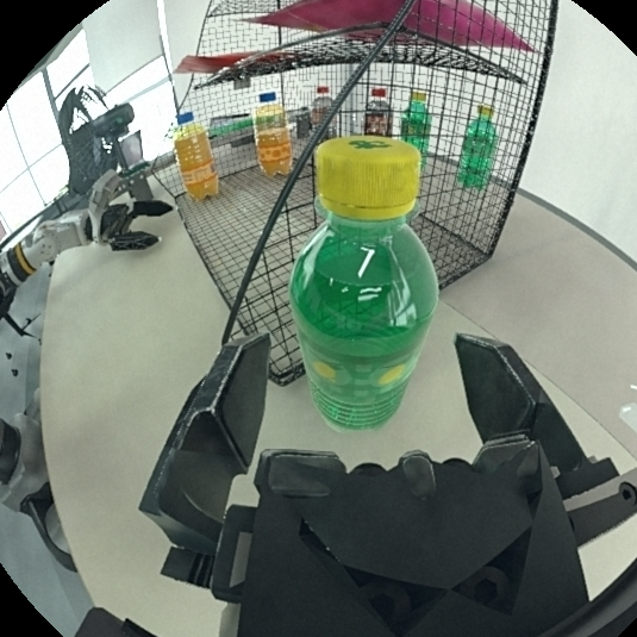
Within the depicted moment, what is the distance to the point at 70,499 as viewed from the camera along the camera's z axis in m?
0.14

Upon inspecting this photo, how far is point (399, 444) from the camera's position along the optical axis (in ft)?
0.54

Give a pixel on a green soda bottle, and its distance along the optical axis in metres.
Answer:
[348, 281], 0.081 metres

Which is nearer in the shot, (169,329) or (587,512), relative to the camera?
(587,512)

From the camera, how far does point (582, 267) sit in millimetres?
272

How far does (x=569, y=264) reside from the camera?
0.28 m

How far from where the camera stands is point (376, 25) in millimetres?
79

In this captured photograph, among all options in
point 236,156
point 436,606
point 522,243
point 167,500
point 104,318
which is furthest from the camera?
point 236,156

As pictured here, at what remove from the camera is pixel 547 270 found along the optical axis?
26.7 centimetres

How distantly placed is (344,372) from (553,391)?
19.8 cm

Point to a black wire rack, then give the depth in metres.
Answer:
(373, 54), 0.075 metres

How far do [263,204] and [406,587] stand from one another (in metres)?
0.45

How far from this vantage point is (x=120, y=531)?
0.13 metres

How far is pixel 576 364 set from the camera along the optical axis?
0.591 ft

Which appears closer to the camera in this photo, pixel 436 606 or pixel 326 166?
pixel 436 606

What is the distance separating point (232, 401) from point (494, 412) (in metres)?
0.07

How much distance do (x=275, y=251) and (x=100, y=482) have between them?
28.9 cm

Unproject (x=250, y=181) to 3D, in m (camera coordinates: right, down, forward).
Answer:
(-0.128, -0.254, 0.472)

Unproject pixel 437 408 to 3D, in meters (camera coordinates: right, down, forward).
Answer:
(0.083, 0.063, 0.177)

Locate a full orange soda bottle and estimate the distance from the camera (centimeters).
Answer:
(204,181), 41.7 centimeters
